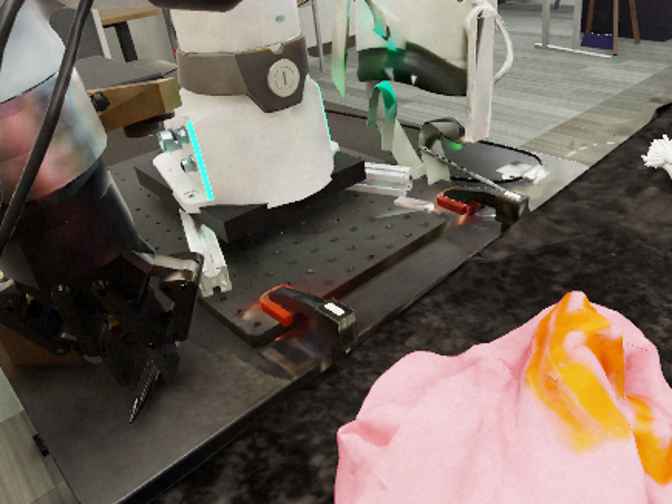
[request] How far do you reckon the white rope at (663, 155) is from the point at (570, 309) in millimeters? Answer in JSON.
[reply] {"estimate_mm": 313}
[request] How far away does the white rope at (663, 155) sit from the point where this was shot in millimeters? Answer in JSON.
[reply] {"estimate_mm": 469}
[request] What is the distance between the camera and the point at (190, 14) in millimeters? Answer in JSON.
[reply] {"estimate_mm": 451}
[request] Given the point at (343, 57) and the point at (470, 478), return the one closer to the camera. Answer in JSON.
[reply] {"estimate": "point at (470, 478)"}
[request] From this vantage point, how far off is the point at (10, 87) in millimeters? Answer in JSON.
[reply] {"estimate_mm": 236}
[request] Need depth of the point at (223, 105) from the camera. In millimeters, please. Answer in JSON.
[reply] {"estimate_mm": 485}
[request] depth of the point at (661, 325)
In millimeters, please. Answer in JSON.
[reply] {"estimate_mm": 335}
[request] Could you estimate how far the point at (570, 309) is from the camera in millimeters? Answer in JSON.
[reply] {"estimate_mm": 240}
